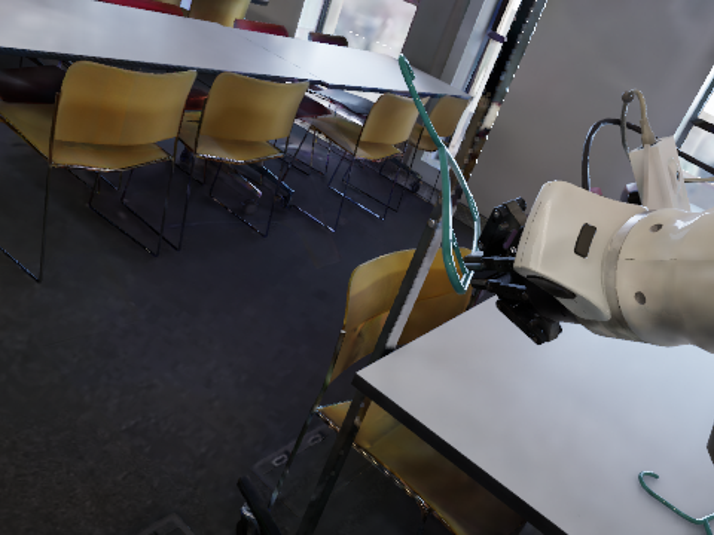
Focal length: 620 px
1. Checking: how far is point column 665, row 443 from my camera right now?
approximately 110 cm
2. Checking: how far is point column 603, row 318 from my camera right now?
approximately 39 cm
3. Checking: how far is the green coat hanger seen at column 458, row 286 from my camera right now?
approximately 51 cm
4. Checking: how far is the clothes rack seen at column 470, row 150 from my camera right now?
approximately 91 cm
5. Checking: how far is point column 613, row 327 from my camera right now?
approximately 39 cm
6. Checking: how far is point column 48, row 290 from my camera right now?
approximately 212 cm
